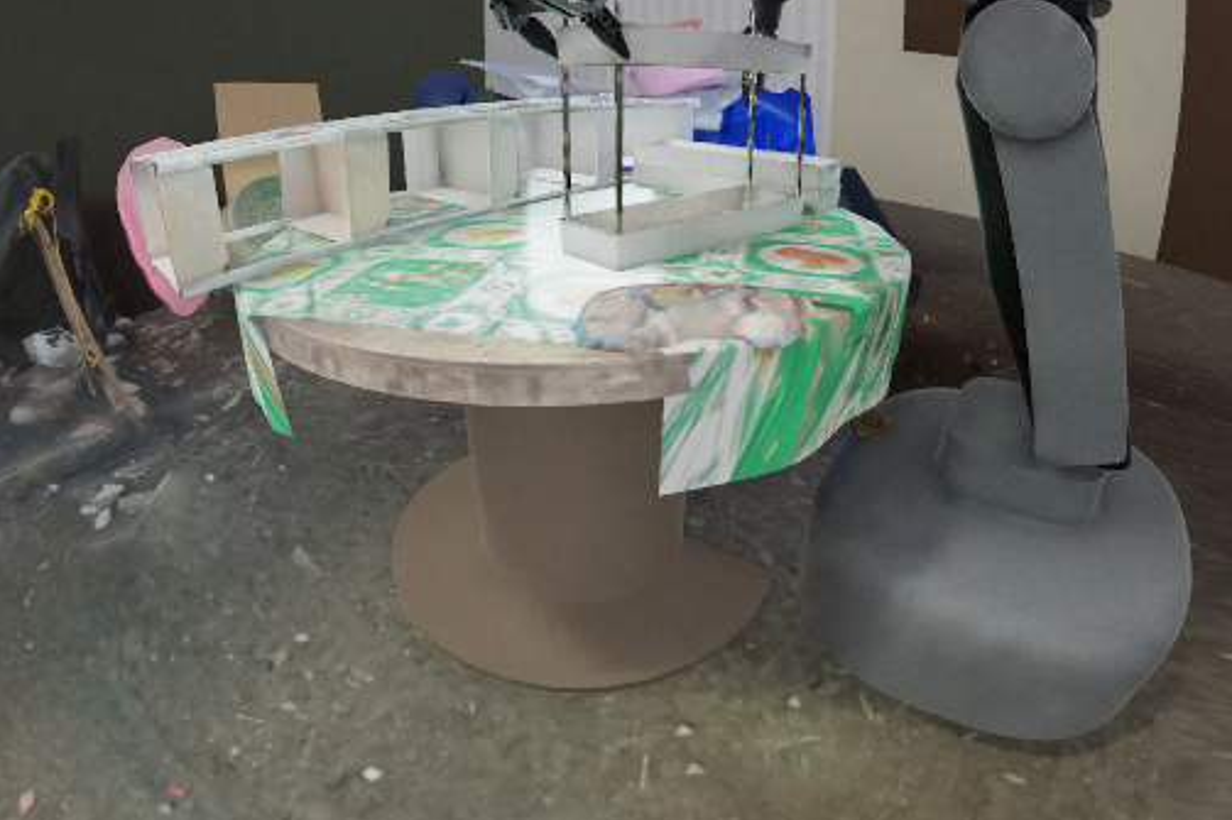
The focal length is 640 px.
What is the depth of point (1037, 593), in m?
0.532
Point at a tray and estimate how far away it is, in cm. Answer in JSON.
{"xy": [696, 155], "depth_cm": 96.6}
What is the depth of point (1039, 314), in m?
0.579
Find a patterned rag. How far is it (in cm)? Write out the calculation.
Location: (652, 304)
Opposite edges: (575, 318), (812, 314)
Size in pixels = sqrt((812 - 575)**2 + (318 - 314)**2) = 237 px
Physical size ~ 19.5 cm
Distance from the camera = focal length * physical size / size in pixels = 640 * 19.5 / 237 = 52.7 cm
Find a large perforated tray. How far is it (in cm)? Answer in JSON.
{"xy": [772, 57], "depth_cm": 68.9}
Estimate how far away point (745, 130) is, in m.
1.609
